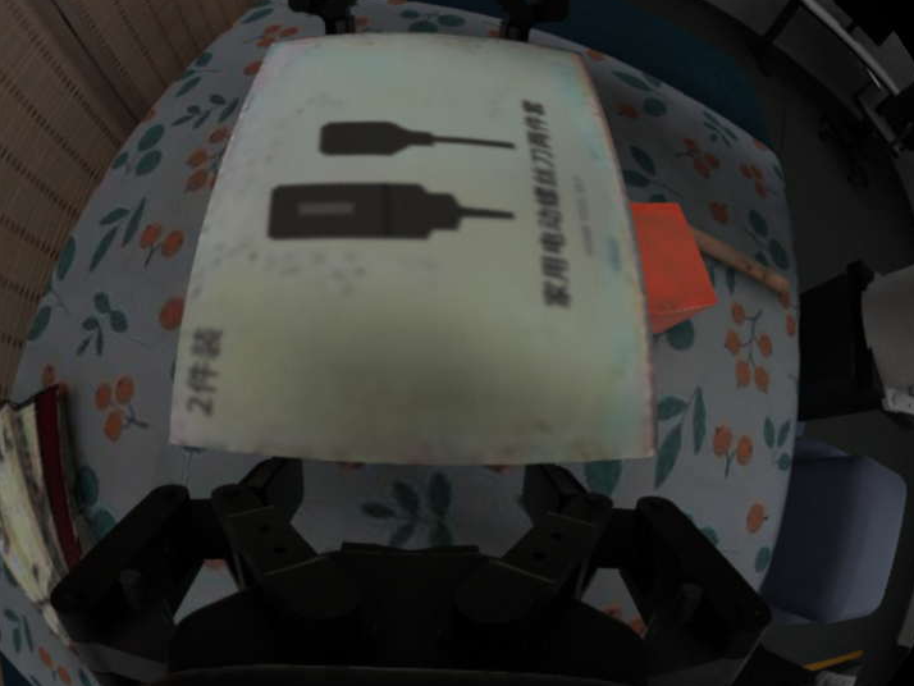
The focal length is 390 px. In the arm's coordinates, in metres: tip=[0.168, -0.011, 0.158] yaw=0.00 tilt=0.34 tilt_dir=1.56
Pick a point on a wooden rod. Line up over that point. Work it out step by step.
Wooden rod: pixel (725, 257)
Going straight down, the gripper lands at: (413, 460)
Gap right in the image ~ 0.256 m
Gap up in the image ~ 0.153 m
Image right, in the arm's axes = (cos(yaw), sin(yaw)) = (cos(0.00), sin(0.00)) = (1.000, 0.000)
Image up, in the arm's axes = (-sin(yaw), cos(yaw)) = (0.000, 1.000)
Move = gap right * image right + gap up * image up = 0.256 * (1.000, 0.000) + 0.153 * (0.000, 1.000) = (0.256, 0.153) m
New position = tip + move = (0.168, -0.011) + (0.256, 0.153) = (0.424, 0.142) m
Distance to move = sqrt(0.256**2 + 0.153**2) = 0.298 m
Lined up before moving (within 0.02 m)? 0.298 >= 0.02, so no
